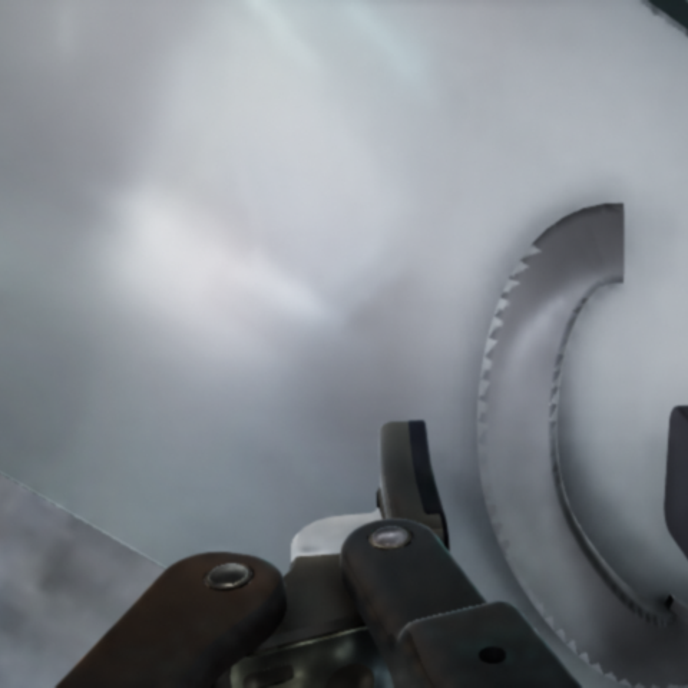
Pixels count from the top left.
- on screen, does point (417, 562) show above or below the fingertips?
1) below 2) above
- 1
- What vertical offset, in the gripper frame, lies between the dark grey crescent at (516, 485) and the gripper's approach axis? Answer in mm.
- down by 17 mm
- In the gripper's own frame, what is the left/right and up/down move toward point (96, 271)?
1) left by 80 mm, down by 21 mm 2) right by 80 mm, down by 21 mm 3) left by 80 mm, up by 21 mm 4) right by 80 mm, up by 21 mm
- 3
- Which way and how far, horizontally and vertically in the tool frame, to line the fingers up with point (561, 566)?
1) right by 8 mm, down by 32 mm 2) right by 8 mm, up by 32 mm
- 1
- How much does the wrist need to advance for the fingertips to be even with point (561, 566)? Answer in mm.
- 23 mm
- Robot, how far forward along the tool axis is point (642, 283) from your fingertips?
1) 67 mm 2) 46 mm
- 2
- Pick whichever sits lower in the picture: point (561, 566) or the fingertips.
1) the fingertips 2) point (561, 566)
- 2
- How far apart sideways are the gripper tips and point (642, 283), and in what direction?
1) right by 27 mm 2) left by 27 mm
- 1
